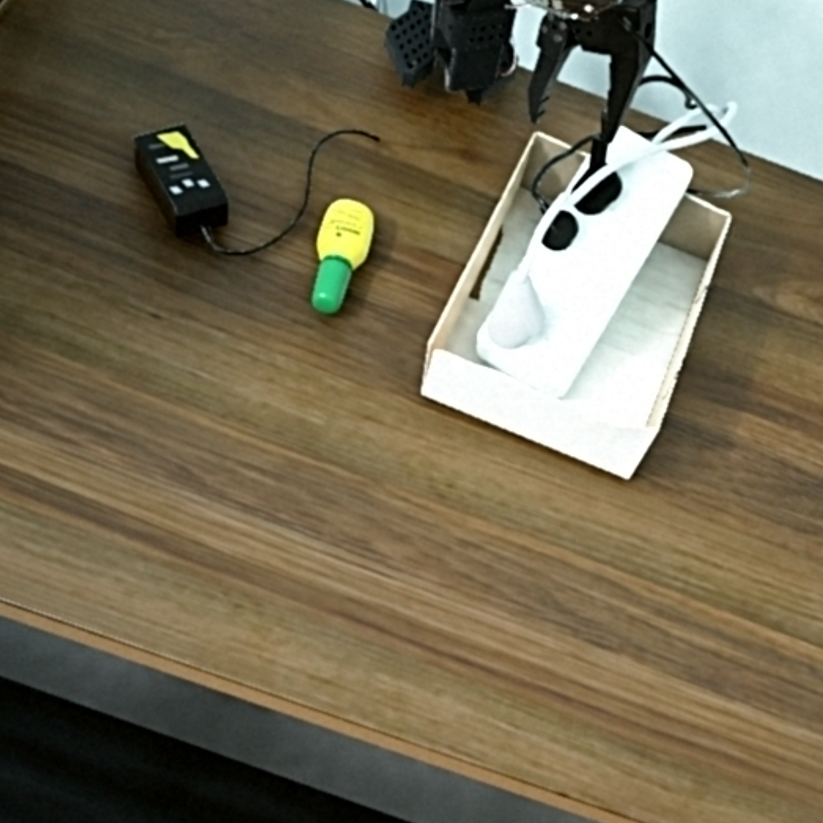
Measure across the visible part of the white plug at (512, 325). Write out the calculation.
Actual size ≈ 5.5 cm
Endpoints: (501, 349), (534, 284)
Apparent size = sqrt((534 - 501)^2 + (349 - 284)^2) = 73 px
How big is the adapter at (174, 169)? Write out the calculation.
Actual size ≈ 9.2 cm
Endpoints: (152, 131), (212, 235)
Apparent size = sqrt((212 - 152)^2 + (235 - 131)^2) = 120 px
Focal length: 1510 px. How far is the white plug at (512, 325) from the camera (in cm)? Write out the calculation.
Distance = focal length * actual size / apparent size = 1510 * 5.5 / 73 = 113.8 cm
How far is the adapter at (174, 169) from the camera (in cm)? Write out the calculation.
Distance = focal length * actual size / apparent size = 1510 * 9.2 / 120 = 115.8 cm
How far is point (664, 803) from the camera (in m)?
1.00
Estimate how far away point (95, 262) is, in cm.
110.9
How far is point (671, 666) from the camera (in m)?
1.05
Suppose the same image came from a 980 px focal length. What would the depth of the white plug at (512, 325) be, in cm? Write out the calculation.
Distance = focal length * actual size / apparent size = 980 * 5.5 / 73 = 73.8 cm
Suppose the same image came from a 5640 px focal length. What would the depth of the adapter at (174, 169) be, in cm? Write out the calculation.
Distance = focal length * actual size / apparent size = 5640 * 9.2 / 120 = 432.4 cm
